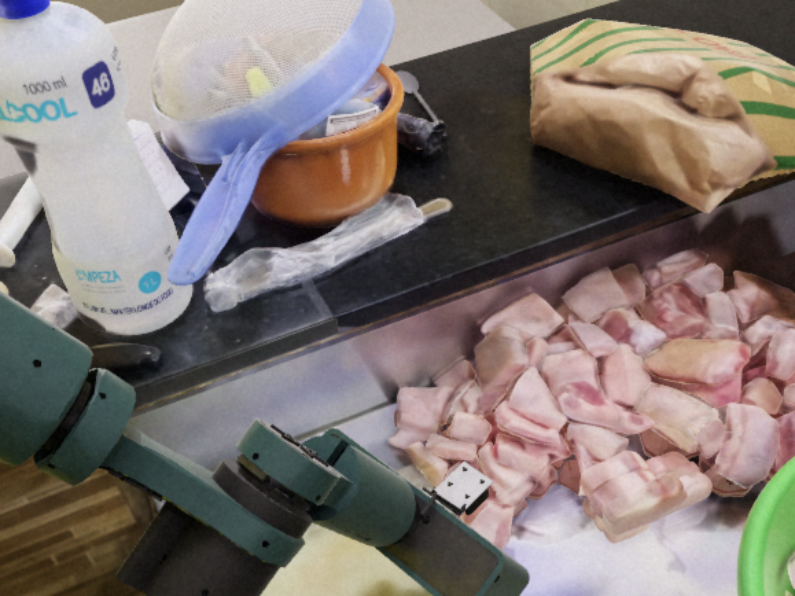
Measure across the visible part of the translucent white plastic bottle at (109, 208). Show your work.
Real span ≈ 22.0 cm
Opposite edges: (20, 19), (164, 326)
Span in the image = sqrt((164 - 20)^2 + (326 - 19)^2) = 339 px
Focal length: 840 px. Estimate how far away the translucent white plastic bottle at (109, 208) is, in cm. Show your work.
Distance from the camera = focal length * real span / span in the image = 840 * 22.0 / 339 = 54.5 cm
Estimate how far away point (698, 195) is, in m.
0.675
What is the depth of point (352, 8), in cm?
61.6
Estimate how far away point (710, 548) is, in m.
0.710
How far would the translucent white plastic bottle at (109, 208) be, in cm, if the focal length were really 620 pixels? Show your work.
Distance from the camera = focal length * real span / span in the image = 620 * 22.0 / 339 = 40.2 cm
